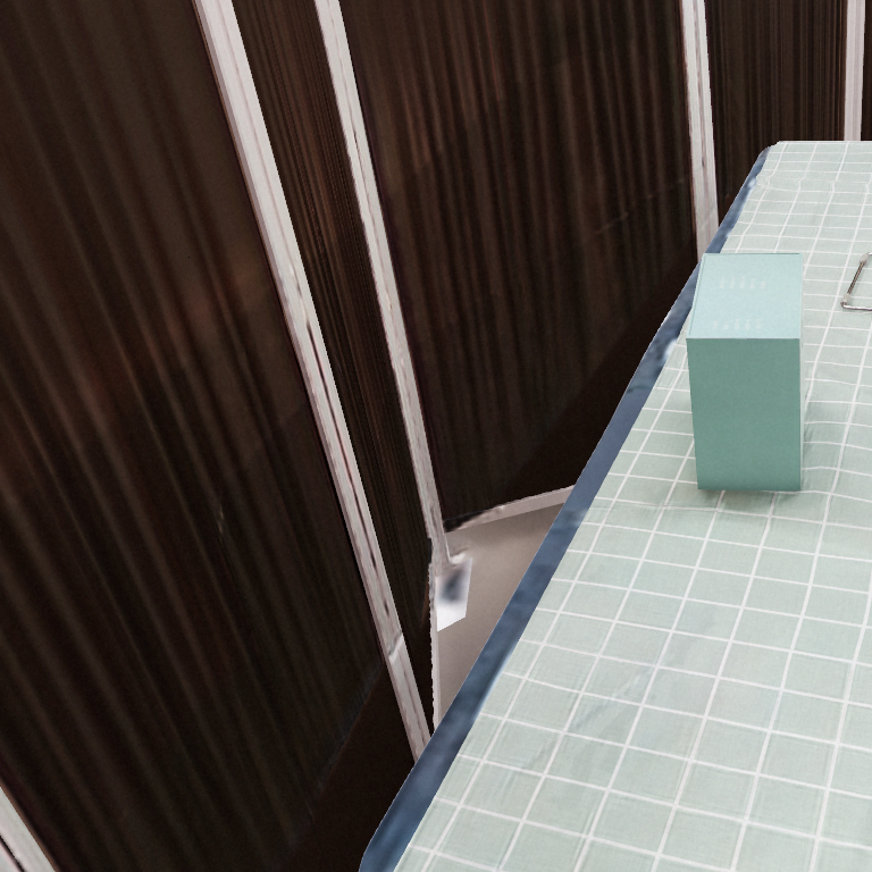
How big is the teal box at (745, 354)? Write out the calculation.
Actual size ≈ 22.3 cm
Edges: (745, 253), (745, 490)
Size in pixels = 490 - 253 = 237 px
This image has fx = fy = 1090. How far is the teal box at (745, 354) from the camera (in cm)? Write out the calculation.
Distance from the camera = focal length · actual size / size in pixels = 1090 · 22.3 / 237 = 102.6 cm
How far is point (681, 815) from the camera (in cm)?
71.9
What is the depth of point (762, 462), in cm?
97.4
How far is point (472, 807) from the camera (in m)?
0.741
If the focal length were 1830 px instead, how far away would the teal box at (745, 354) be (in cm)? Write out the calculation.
Distance from the camera = focal length · actual size / size in pixels = 1830 · 22.3 / 237 = 172.2 cm
